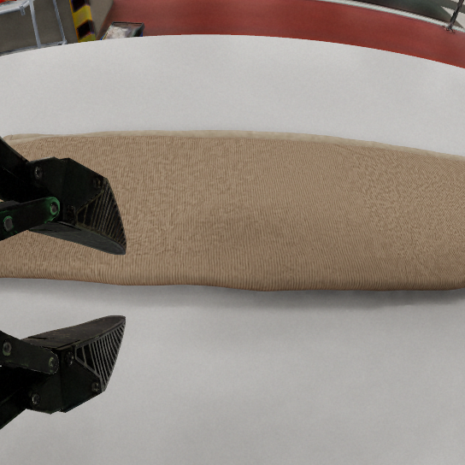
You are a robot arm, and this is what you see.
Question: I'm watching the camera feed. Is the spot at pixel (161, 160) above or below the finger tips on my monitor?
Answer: above

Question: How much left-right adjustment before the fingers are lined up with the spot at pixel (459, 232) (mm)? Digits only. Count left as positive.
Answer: -263

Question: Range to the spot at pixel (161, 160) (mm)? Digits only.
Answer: 323

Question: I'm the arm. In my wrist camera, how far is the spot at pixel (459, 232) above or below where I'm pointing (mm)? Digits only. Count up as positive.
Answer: 46

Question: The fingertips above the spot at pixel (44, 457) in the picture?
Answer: yes

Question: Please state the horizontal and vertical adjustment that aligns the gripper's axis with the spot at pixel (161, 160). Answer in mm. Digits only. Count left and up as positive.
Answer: 15, 111

